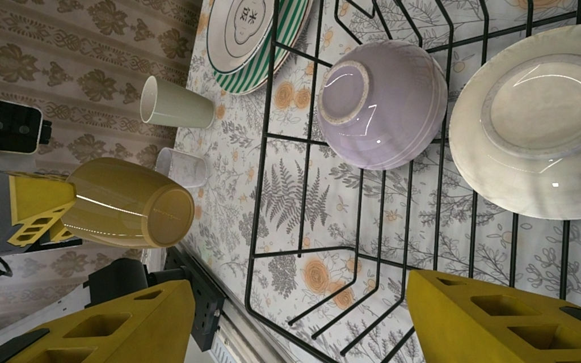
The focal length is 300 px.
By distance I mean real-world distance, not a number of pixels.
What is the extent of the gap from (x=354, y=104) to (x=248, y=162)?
0.911 ft

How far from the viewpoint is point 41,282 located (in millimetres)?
683

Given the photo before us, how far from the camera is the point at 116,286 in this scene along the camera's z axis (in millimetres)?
438

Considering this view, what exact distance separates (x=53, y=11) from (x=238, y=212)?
1.733 feet

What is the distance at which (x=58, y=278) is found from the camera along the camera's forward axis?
703 millimetres

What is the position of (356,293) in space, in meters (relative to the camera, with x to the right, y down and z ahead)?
(0.071, 0.120, 0.318)

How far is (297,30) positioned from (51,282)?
780 mm

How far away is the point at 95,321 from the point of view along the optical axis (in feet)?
0.235

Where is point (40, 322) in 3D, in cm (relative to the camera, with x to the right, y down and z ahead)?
(-35.7, 20.1, 42.2)

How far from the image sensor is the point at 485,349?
0.057 metres

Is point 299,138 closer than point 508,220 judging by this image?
No

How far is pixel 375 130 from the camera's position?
0.228 meters

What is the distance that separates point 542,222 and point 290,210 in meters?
0.262

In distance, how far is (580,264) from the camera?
19.7 centimetres

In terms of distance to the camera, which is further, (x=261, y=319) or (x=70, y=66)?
(x=70, y=66)

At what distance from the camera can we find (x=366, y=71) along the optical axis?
22.2 cm

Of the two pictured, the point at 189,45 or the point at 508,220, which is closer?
the point at 508,220
